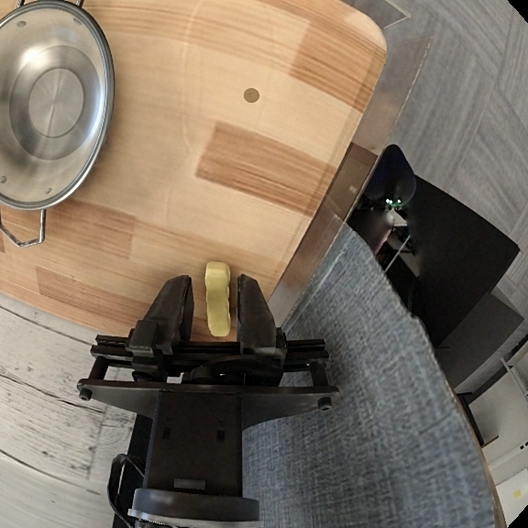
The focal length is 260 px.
The sideways correction needed to align the end effector with the silver metal container at [21, 102] is 10.2 centimeters to the left.
Relative to the gripper, the point at [338, 137] is on the right.
The yellow block at [216, 316] lies ahead of the gripper tips, along the gripper axis, by 0.9 centimeters.
Measured at the fingertips, my distance to the point at [207, 24] is 13.1 centimeters.
